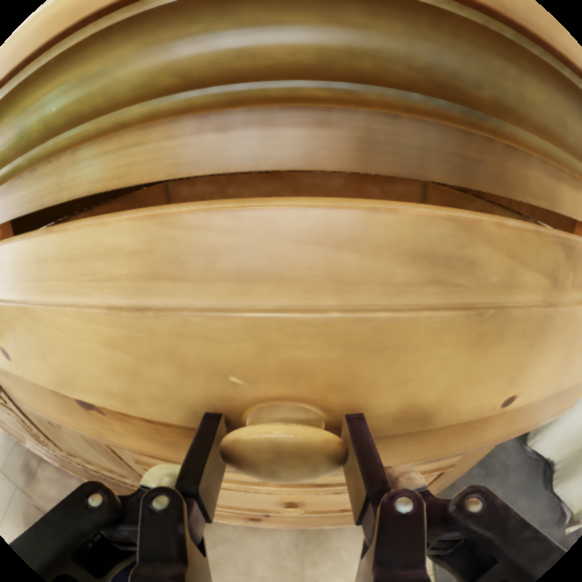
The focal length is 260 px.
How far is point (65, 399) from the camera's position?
10.0 cm

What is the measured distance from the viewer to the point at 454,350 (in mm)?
71

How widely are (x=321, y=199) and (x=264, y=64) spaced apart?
0.200 feet

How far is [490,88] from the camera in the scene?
62mm

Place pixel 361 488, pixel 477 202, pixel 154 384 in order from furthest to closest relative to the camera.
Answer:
pixel 477 202, pixel 154 384, pixel 361 488

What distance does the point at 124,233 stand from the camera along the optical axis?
0.061 meters

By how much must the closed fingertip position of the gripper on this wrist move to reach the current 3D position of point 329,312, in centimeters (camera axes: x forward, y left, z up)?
(-2.6, -1.2, 4.9)

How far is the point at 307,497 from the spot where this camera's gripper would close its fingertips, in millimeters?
397

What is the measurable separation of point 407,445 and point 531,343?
0.240 ft

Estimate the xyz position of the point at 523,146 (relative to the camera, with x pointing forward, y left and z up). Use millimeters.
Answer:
(86, -126, 78)

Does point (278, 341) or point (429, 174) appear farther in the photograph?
point (429, 174)

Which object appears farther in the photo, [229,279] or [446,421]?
[446,421]

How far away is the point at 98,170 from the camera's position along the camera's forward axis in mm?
108

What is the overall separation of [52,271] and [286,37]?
11.6cm

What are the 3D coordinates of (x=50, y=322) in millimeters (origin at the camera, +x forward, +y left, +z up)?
(71, 94, -12)

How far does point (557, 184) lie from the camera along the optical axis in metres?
0.099

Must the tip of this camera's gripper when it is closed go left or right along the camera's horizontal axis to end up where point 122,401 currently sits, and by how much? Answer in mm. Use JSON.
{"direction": "left", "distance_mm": 72}

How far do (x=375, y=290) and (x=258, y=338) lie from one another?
0.109ft

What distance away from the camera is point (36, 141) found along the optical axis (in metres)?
0.077

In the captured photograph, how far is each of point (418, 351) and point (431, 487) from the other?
560 mm

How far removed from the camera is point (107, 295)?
67 mm

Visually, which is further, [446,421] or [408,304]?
[446,421]

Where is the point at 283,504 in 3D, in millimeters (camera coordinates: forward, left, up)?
(378, 15, -400)

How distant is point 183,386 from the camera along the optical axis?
8.2 cm

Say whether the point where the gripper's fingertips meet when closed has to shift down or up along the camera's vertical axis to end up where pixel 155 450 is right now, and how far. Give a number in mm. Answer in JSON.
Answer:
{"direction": "down", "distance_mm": 36}

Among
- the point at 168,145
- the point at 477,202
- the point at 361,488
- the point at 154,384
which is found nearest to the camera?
the point at 361,488

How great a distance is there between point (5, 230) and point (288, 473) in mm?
294
